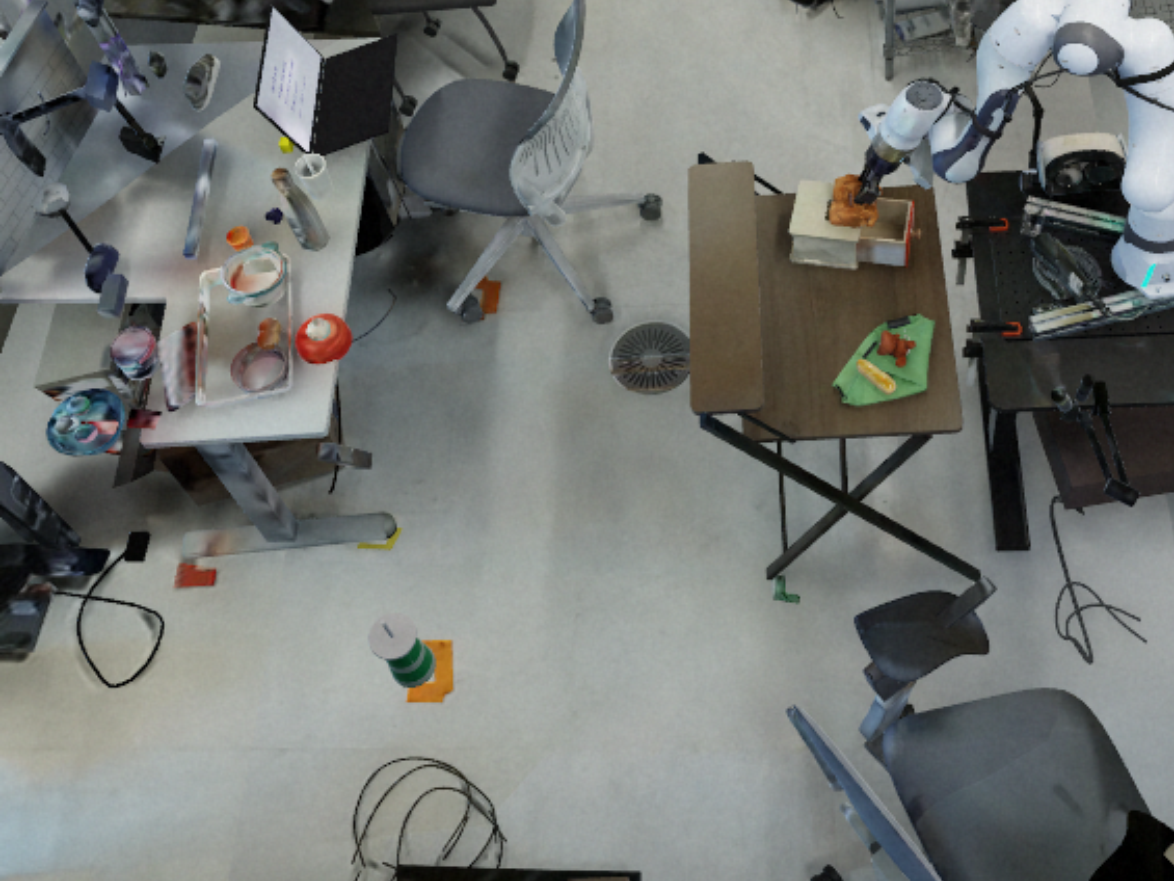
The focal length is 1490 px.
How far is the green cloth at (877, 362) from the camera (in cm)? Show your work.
Physical size: about 18.8 cm
Edges: (841, 370), (930, 351)
Size in the image = sqrt((930 - 841)^2 + (370 - 351)^2) = 91 px
Distance = focal length * physical size / size in the image = 1490 * 18.8 / 91 = 307.8 cm
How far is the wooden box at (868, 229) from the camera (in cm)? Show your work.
Physical size: about 28.1 cm
Edges: (792, 220), (920, 236)
Size in the image = sqrt((920 - 792)^2 + (236 - 220)^2) = 129 px
Distance = focal length * physical size / size in the image = 1490 * 28.1 / 129 = 324.6 cm
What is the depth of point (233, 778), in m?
3.470
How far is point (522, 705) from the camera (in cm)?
350.2
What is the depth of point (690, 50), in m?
4.632
